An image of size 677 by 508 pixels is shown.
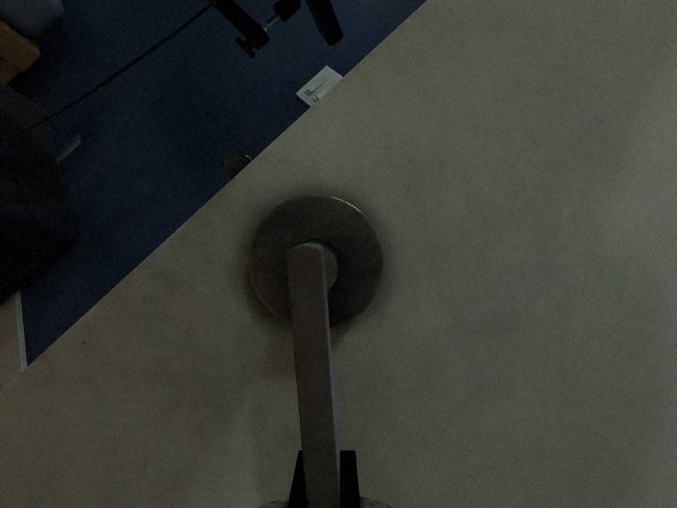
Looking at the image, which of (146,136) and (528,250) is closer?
(528,250)

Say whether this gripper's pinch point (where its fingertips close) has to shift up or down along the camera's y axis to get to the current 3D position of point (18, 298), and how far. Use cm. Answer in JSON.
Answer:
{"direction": "down", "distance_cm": 4.2}

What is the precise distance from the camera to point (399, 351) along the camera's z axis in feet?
0.586

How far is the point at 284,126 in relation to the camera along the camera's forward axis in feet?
2.828

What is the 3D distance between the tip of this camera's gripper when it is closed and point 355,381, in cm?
4.6

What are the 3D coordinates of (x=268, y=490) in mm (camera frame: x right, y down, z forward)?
(-39, 131, 185)

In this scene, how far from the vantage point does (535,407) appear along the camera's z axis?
18.2cm

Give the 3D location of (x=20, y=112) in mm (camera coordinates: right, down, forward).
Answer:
(-1205, -536, 1266)

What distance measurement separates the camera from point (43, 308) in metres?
0.969

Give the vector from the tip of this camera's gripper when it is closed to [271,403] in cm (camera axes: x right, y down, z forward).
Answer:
(-3.2, -1.4, 3.5)

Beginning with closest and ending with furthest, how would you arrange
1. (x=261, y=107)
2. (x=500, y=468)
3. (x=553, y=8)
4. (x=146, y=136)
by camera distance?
(x=553, y=8) → (x=500, y=468) → (x=261, y=107) → (x=146, y=136)

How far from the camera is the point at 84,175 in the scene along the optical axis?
115.7 centimetres

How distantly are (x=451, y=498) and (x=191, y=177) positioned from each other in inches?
37.27

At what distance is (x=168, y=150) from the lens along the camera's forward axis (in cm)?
101.9

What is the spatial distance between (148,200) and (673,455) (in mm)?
1105

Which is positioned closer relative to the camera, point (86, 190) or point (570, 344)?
point (570, 344)

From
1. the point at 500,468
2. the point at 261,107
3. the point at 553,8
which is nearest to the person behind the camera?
the point at 553,8

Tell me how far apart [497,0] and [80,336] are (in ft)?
0.895

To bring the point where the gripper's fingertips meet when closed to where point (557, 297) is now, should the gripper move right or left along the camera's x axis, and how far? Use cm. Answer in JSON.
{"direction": "right", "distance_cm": 12.1}

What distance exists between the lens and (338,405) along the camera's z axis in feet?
0.593

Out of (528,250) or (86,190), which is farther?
(86,190)

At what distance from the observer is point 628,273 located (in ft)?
0.578

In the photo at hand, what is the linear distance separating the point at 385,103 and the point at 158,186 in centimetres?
98.2

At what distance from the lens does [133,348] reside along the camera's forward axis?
0.581 feet

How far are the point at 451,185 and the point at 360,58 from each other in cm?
81.6

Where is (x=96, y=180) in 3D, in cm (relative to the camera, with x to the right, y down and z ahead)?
(-80.7, -24.5, 111.4)

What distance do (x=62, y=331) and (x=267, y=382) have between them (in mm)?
1020
